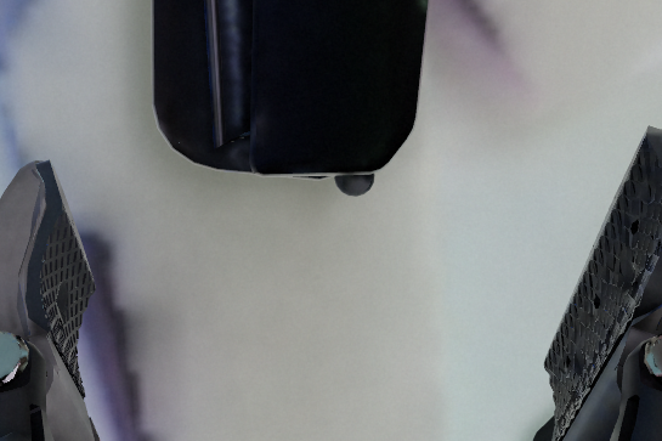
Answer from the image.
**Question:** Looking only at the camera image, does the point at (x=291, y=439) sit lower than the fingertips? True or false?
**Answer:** True.

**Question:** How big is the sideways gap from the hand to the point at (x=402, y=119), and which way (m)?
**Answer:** It's 0.014 m to the right.

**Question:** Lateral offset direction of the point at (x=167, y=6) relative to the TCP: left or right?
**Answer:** I'm going with left.

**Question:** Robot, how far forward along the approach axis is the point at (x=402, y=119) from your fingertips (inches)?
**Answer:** Close to 1.1 in.

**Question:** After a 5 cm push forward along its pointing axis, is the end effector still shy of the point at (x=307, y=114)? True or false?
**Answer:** False.

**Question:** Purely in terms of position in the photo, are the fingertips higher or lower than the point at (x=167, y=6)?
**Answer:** The fingertips are lower in the photo.

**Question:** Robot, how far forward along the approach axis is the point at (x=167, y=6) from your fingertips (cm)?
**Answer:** About 4.1 cm.

